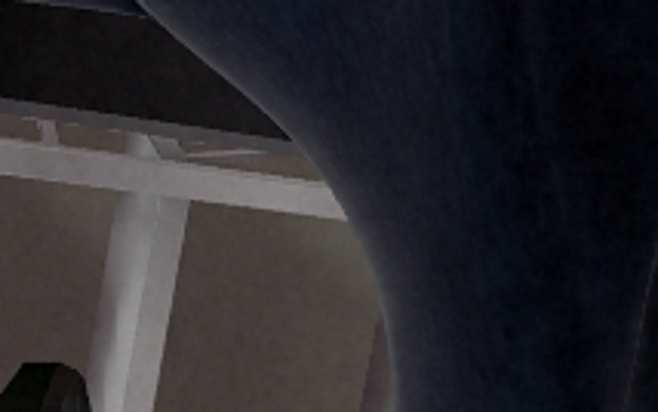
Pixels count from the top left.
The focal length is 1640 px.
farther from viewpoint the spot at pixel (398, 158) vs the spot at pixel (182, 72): The spot at pixel (182, 72).
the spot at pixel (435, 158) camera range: 6 inches.
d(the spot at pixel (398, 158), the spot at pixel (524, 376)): 1 inch.
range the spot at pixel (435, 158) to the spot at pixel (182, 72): 17 inches.
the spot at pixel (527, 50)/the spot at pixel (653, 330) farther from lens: The spot at pixel (653, 330).
